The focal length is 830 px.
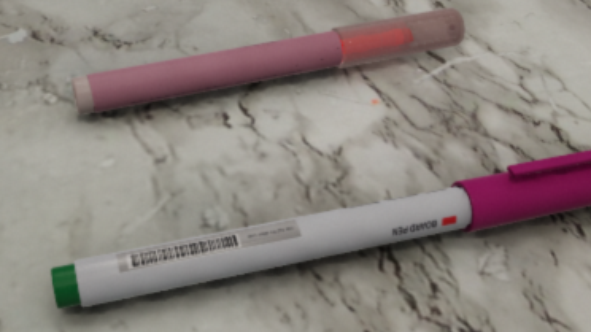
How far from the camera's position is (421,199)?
0.650 ft

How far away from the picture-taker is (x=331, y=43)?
0.802 ft

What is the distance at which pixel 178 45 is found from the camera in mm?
259

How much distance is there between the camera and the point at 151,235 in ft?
0.657

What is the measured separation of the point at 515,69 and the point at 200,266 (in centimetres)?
13.1

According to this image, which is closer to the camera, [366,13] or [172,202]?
[172,202]

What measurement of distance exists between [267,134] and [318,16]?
0.064 m

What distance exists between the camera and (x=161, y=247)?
0.183 metres

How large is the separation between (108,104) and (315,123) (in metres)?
0.058

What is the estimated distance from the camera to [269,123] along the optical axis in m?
0.234

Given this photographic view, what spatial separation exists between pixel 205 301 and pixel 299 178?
0.046 meters

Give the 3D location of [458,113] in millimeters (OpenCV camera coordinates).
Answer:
(48, -15, 242)

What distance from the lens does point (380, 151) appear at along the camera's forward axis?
0.748 feet

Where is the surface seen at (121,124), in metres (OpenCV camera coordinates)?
(-0.048, -0.012, 0.230)

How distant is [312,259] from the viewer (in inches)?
7.78

